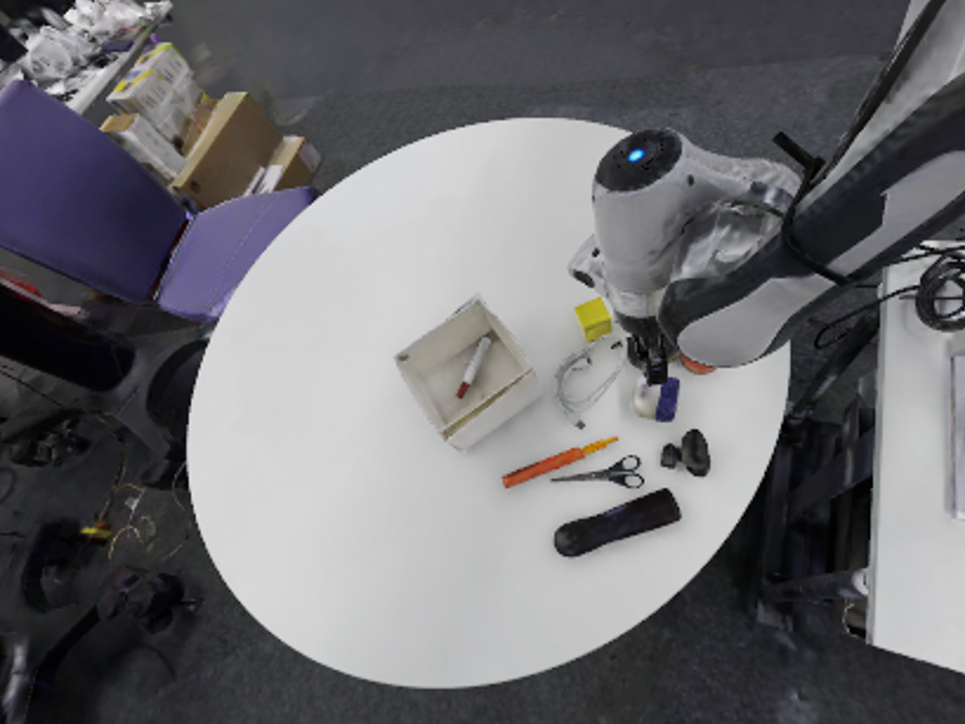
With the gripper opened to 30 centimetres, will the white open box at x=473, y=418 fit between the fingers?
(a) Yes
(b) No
(a) Yes
